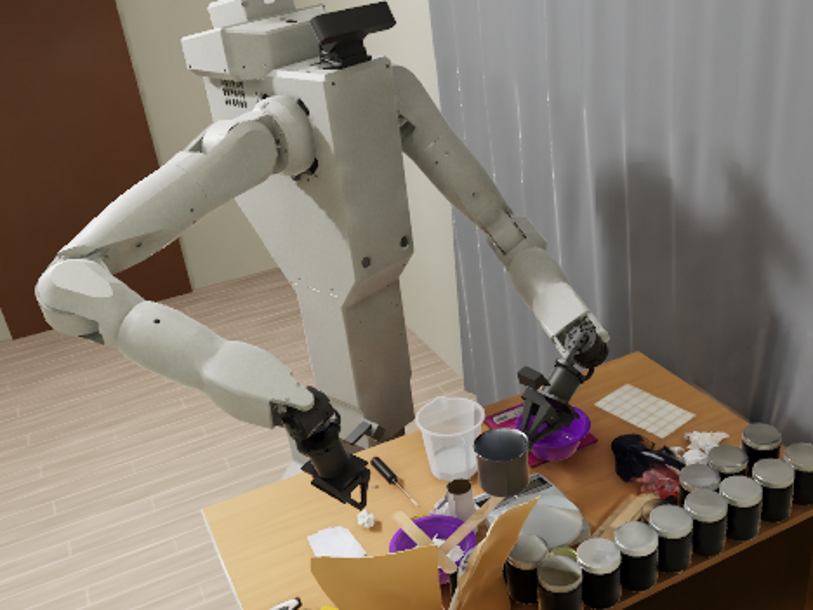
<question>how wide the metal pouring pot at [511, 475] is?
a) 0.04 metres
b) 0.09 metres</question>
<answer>b</answer>
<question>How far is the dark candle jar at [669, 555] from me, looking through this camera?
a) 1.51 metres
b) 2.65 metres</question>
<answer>a</answer>
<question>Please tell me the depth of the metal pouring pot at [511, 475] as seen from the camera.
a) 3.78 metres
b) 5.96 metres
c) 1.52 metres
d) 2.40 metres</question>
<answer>c</answer>
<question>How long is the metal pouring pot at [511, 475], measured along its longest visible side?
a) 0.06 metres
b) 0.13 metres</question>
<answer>b</answer>
